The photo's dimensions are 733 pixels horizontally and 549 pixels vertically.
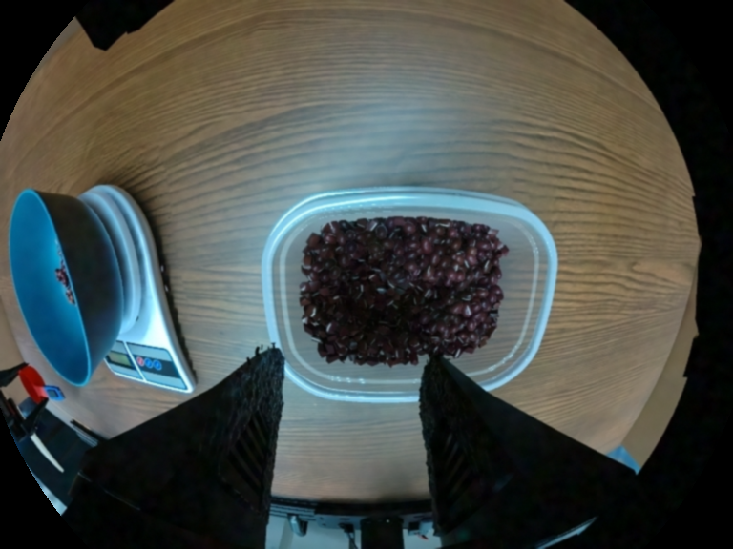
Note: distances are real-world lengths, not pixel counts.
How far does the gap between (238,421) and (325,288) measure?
10.6 cm

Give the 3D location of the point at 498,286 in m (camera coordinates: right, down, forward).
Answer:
(0.091, 0.008, 0.169)

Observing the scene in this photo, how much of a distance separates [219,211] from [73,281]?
125 millimetres

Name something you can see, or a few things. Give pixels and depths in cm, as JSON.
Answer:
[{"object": "blue bowl", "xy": [91, 254], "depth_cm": 11.4}, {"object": "clear plastic container", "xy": [282, 249], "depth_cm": 13.1}]

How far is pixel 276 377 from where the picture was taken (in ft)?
0.281

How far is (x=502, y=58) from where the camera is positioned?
151 mm

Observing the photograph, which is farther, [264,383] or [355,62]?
[355,62]

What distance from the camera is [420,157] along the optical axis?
17.8 cm

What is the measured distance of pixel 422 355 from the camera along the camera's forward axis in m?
0.175

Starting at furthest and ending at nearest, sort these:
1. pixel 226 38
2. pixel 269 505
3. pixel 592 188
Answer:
pixel 592 188 → pixel 226 38 → pixel 269 505

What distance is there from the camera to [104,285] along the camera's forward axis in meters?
0.126

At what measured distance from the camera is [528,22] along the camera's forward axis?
0.135 m

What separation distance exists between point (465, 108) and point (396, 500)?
0.490m

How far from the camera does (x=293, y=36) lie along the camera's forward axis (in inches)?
5.78

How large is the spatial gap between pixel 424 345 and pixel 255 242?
5.79 inches

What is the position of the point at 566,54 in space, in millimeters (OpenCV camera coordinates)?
(191, -210, 142)

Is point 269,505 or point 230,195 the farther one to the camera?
point 230,195

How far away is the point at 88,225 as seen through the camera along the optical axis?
4.57 inches
